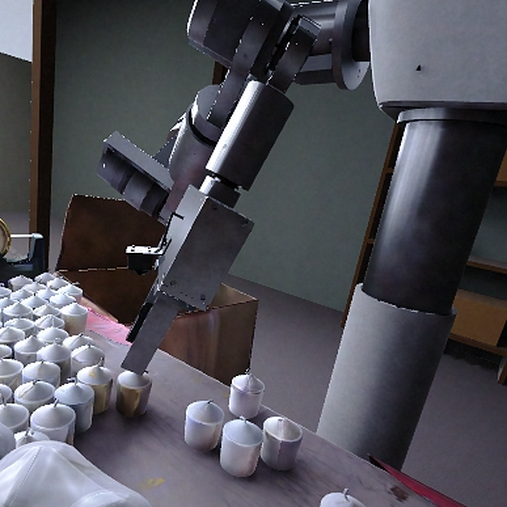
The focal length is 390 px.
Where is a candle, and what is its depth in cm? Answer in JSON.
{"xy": [138, 396], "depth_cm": 41.3}
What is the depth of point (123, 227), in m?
1.004
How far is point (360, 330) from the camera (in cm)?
66.0
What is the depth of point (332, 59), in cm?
62.4
